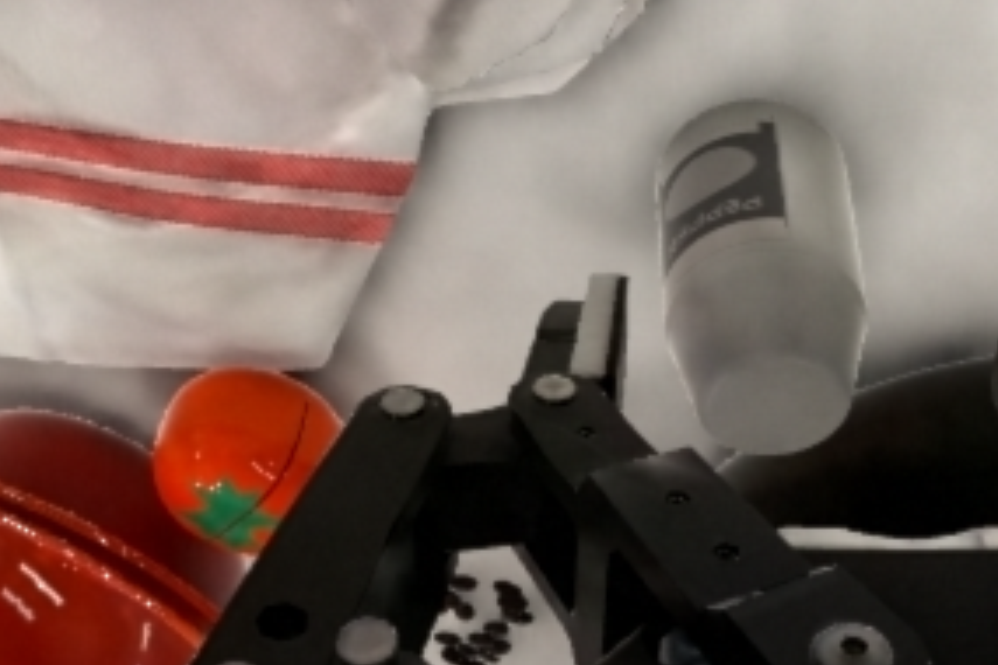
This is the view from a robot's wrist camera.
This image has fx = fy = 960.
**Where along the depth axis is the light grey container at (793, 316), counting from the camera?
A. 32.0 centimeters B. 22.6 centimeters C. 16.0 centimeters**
C

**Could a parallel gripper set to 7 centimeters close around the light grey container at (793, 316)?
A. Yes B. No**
A

